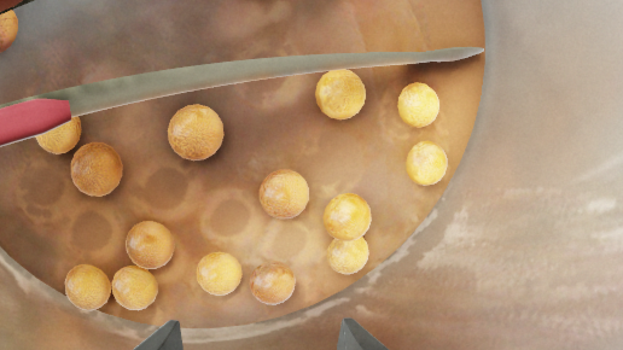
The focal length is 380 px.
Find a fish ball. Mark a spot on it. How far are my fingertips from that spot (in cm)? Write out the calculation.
Where the fingertips would meet: pixel (259, 335), depth ≈ 11.0 cm
Fish ball: pixel (187, 135), depth ≈ 16.6 cm
Forward = object depth − fingertip depth = 16.6 − 11.0 = 5.6 cm
Right of the fingertips ≈ -3.6 cm
Down from the fingertips ≈ -7.0 cm
Distance = √(forward² + right² + down²) = √(5.6² + (-3.6)² + (-7.0)²) = 9.7 cm
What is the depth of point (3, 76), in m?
0.15
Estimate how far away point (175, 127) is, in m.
0.17
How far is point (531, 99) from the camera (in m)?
0.17
